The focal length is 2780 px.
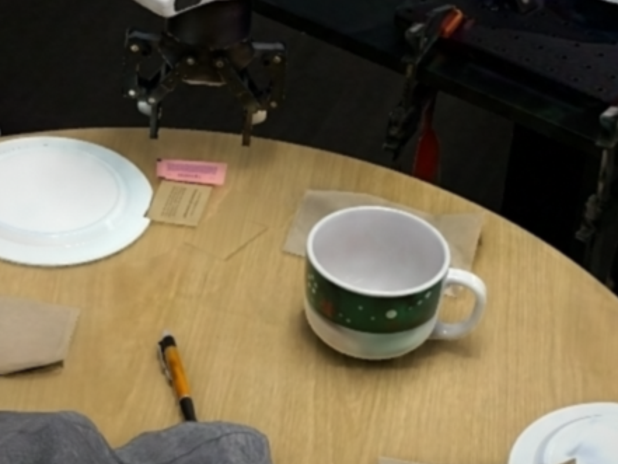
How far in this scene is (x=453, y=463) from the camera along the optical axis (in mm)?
2230

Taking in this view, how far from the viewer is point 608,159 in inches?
97.46

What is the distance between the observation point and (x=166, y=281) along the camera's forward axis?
238.4 centimetres

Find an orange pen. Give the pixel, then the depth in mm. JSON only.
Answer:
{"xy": [189, 411], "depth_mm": 2236}

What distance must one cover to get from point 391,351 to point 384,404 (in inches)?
1.81

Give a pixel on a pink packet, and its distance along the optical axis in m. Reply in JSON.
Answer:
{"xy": [178, 173], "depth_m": 2.501}

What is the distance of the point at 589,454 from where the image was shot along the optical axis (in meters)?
2.23

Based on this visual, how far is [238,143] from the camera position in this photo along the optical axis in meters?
2.55

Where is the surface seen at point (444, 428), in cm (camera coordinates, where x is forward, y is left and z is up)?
(226.3, -11.1, -16.0)

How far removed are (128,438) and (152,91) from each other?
371 millimetres

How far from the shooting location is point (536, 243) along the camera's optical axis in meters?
2.47

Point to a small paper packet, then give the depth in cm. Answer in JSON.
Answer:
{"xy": [167, 199], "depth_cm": 247.0}

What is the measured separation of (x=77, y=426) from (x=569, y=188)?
71.2 centimetres

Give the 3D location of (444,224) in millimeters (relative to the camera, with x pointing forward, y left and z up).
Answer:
(2470, -121, 6)

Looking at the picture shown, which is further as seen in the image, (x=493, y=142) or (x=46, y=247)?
(x=493, y=142)

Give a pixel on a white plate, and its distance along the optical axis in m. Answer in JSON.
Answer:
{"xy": [98, 192], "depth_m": 2.453}

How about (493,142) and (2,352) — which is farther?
(493,142)

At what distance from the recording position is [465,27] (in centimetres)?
259.8

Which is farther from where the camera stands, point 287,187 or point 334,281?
point 287,187

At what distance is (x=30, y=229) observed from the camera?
2404 mm

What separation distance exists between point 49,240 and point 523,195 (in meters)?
0.51
